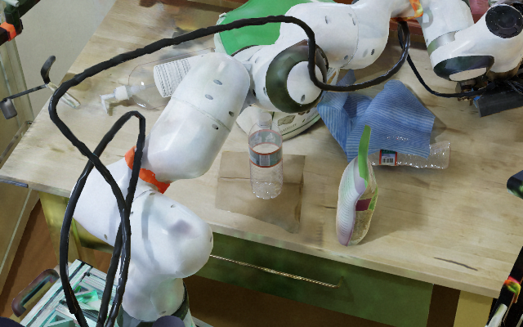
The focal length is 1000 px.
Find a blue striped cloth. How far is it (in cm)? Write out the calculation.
Pixel: (388, 104)
Edges: (324, 123), (435, 117)
Size in pixels = sqrt((435 - 324)^2 + (123 - 117)^2) = 111 px
Actual size ≈ 23.2 cm
Distance from the camera = focal length * actual size / size in pixels = 1000 * 23.2 / 111 = 209.0 cm
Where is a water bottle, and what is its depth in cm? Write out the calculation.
Pixel: (268, 188)
Edges: (249, 160), (282, 160)
Size in pixels = 282 - 249 = 33 px
Actual size ≈ 6.3 cm
Distance from the camera = focal length * actual size / size in pixels = 1000 * 6.3 / 33 = 190.9 cm
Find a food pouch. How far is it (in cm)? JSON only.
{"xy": [350, 229], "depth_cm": 183.9}
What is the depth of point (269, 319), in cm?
252.6
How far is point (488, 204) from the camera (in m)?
1.938
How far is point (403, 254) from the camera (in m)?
1.859
